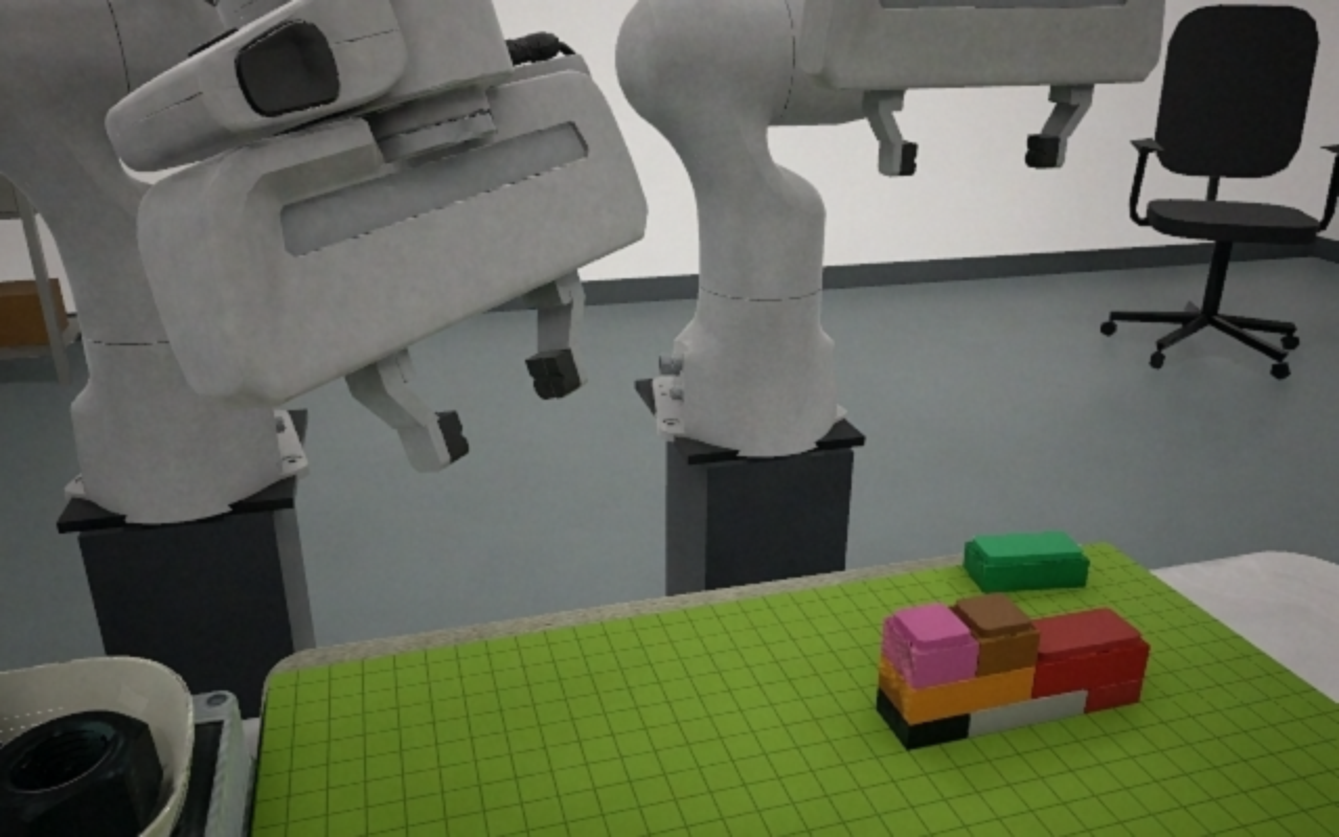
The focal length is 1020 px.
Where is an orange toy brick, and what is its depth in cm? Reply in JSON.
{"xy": [976, 699], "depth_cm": 47.0}
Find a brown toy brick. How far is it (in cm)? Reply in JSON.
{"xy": [1011, 626], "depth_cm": 46.3}
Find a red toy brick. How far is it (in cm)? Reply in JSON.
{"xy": [1101, 651], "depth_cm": 48.5}
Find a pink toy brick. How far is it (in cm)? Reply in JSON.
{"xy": [944, 645], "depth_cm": 45.6}
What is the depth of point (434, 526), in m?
2.313
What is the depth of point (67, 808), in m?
0.347
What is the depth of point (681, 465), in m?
0.982
